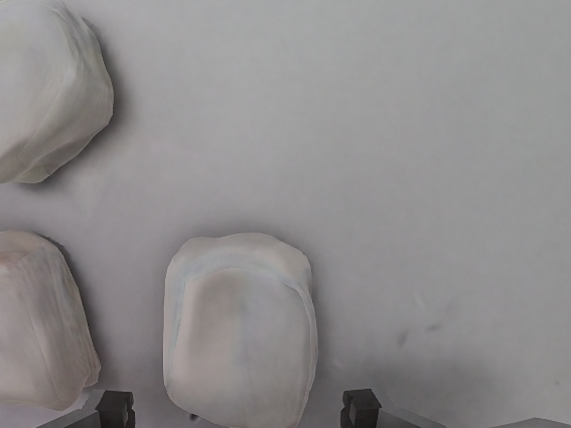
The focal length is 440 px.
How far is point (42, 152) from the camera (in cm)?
17.4
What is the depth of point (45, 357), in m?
0.177
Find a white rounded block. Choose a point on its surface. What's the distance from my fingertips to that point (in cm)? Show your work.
Where the fingertips would meet: pixel (238, 407), depth ≈ 15.5 cm
White rounded block: pixel (241, 354), depth ≈ 19.0 cm
Forward = object depth - fingertip depth = 19.0 - 15.5 = 3.5 cm
Right of the fingertips ≈ 0.2 cm
Down from the fingertips ≈ -1.2 cm
Straight-line distance = √(forward² + right² + down²) = √(3.5² + 0.2² + (-1.2)²) = 3.7 cm
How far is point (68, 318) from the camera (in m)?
0.197
